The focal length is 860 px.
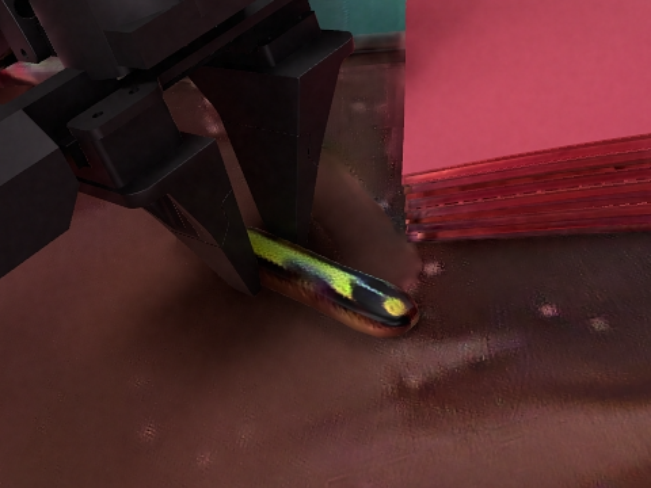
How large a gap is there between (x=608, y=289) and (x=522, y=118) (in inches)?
2.26

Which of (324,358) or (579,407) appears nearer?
(579,407)

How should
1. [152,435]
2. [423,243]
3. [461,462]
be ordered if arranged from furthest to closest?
1. [423,243]
2. [152,435]
3. [461,462]

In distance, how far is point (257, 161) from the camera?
11.22 inches

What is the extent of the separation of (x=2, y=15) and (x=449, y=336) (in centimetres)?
15.6

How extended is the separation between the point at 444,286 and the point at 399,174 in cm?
6.6

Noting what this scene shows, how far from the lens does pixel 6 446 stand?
0.267 metres

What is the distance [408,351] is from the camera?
0.253m

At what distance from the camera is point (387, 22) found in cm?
40.1

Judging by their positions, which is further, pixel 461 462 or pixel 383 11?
pixel 383 11

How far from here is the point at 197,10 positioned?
22.1cm

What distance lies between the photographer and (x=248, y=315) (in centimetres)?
28.3

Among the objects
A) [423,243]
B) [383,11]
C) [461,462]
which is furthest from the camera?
[383,11]

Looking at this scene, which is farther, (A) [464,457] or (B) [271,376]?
(B) [271,376]

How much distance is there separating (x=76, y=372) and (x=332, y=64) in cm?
13.0

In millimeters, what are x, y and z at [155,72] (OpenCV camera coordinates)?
(-46, -46, 233)

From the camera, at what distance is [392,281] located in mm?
278

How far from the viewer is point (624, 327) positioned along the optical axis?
0.792 feet

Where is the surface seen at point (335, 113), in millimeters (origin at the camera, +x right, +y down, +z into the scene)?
(4, -56, 367)

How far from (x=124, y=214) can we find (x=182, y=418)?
0.389 feet

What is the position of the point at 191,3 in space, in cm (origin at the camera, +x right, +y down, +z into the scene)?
(-3.4, -6.1, 22.0)

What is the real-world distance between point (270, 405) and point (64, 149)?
0.302 feet

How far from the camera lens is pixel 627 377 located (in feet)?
0.749
